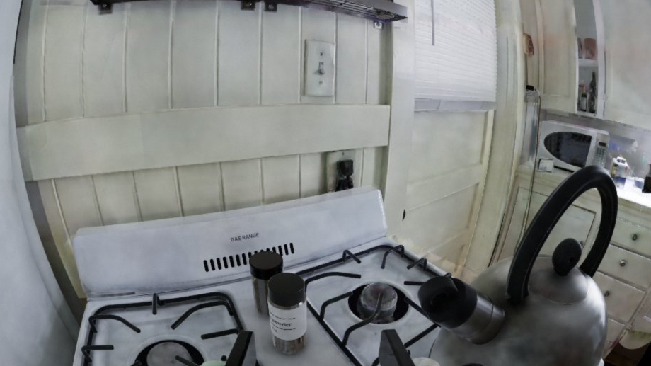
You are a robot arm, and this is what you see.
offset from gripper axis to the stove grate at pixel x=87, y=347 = Left 27.1 cm, then down 12.7 cm.
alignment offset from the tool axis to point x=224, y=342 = Left 12.1 cm, then down 14.8 cm.
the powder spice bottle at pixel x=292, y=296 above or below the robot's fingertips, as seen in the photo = Above.
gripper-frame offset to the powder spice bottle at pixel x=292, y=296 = Left 2.1 cm, then down 3.4 cm, then forward 12.7 cm.
